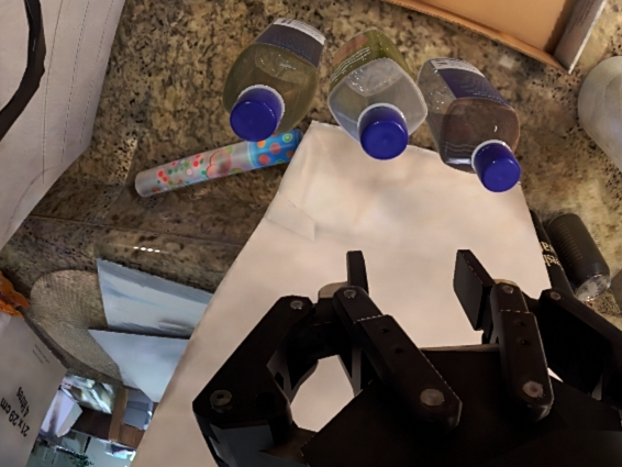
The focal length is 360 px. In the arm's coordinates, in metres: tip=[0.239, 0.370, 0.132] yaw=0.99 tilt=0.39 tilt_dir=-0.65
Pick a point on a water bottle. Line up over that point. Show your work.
Water bottle: at (459, 122)
Spot straight below the gripper: (387, 144)
Error right in the image ≈ 0.051 m
Error up in the image ≈ 0.019 m
Image right, in the arm's axes = (cos(yaw), sin(yaw)) = (cos(0.99), sin(0.99)) = (0.549, 0.836)
Image up, in the arm's axes = (-sin(yaw), cos(yaw)) = (-0.836, 0.549)
Move = error right * image right + error up * image up = 0.051 * (0.549, 0.836) + 0.019 * (-0.836, 0.549) = (0.012, 0.053) m
New position = tip + move = (0.239, 0.370) + (0.012, 0.053) = (0.251, 0.423) m
Distance to move = sqrt(0.012^2 + 0.053^2) = 0.054 m
Already lined up (within 0.02 m)? 0.054 >= 0.02, so no
